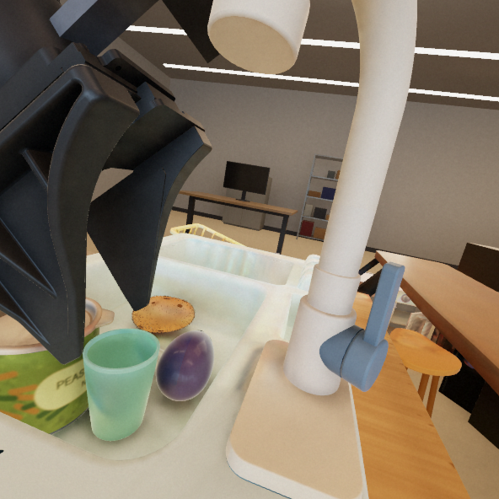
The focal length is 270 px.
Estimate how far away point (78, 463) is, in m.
0.090
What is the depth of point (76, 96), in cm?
8.0
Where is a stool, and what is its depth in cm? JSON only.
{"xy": [411, 343], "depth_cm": 105.4}
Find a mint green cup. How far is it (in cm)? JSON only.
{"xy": [127, 378], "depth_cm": 14.3}
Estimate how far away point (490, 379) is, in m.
0.180
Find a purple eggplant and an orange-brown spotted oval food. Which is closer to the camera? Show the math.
Purple eggplant: at (185, 376), depth ≈ 17.7 cm
Orange-brown spotted oval food: at (159, 313), depth ≈ 25.1 cm
Compare the depths: 17.7 < 25.1
Answer: purple eggplant
